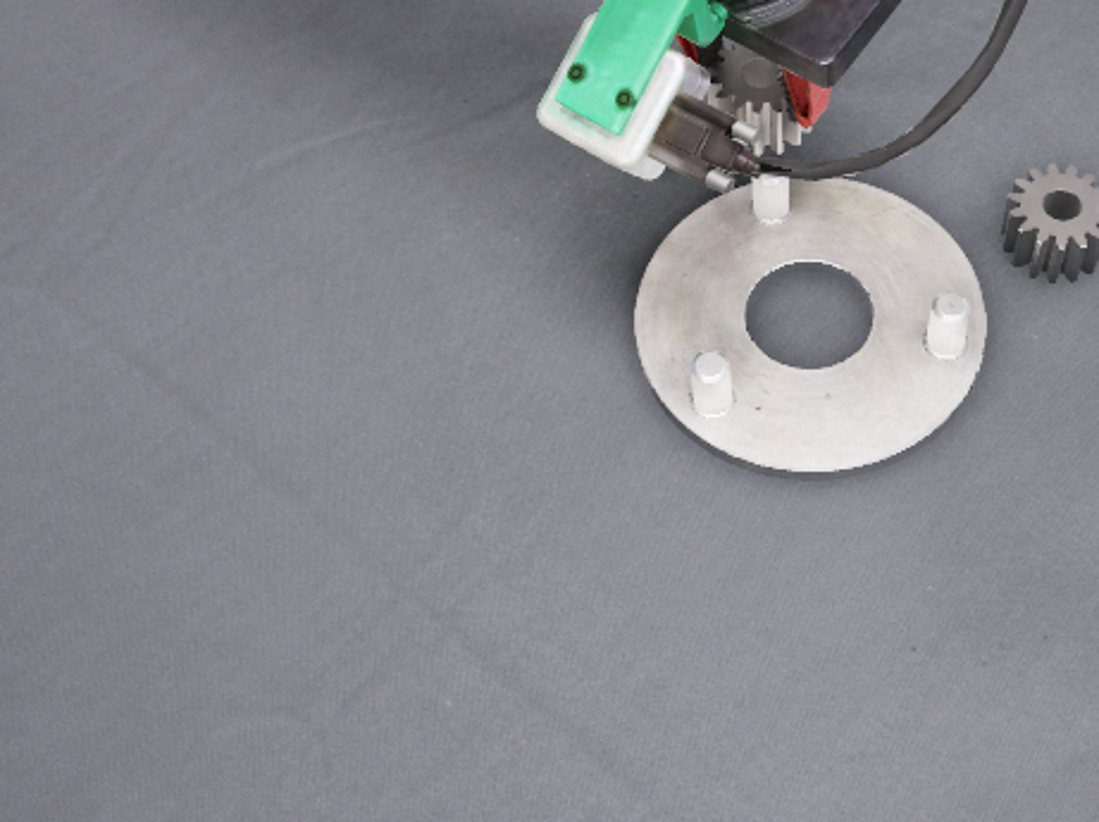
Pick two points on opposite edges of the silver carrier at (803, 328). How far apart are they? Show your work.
Physical size: about 13.6 cm
Edges: (634, 319), (984, 339)
Size in pixels = sqrt((984 - 634)^2 + (339 - 319)^2) = 351 px
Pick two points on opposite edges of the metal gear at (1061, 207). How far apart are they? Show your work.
Physical size: about 4.4 cm
Edges: (1045, 271), (1072, 164)
Size in pixels = sqrt((1072 - 1045)^2 + (271 - 164)^2) = 110 px
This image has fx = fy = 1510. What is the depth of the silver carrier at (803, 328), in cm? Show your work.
Depth = focal length * physical size / size in pixels = 1510 * 13.6 / 351 = 58.5 cm
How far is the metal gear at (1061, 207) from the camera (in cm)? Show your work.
Depth = focal length * physical size / size in pixels = 1510 * 4.4 / 110 = 60.4 cm
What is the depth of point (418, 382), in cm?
59.1
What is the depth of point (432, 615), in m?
0.534
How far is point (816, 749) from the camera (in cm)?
50.1
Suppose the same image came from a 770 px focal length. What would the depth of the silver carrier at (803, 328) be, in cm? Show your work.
Depth = focal length * physical size / size in pixels = 770 * 13.6 / 351 = 29.8 cm
